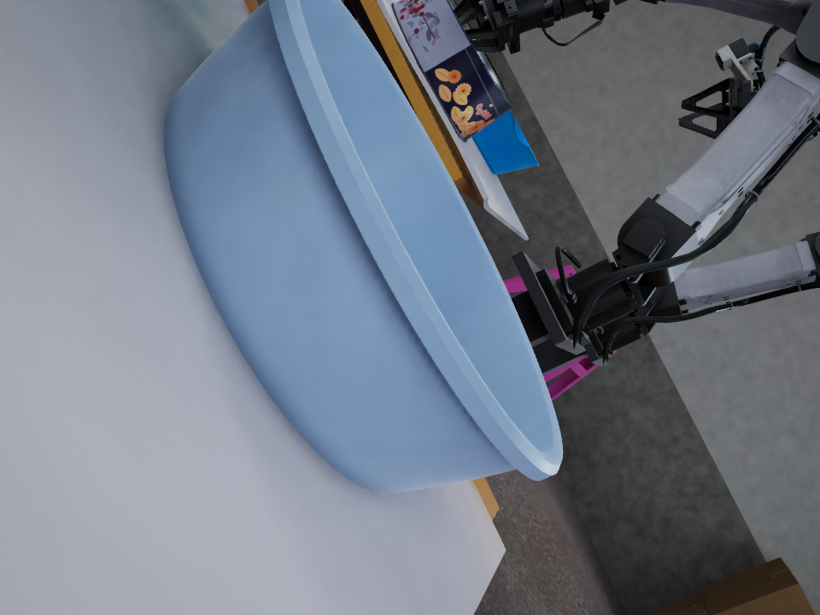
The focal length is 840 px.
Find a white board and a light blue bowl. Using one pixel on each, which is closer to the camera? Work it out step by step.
White board: pixel (494, 190), depth ≈ 117.1 cm
Light blue bowl: pixel (361, 343), depth ≈ 23.1 cm
Compare the depths: 23.1 < 117.1
Closer: light blue bowl
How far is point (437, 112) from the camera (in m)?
0.906
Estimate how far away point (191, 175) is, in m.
0.248
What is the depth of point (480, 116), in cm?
100.1
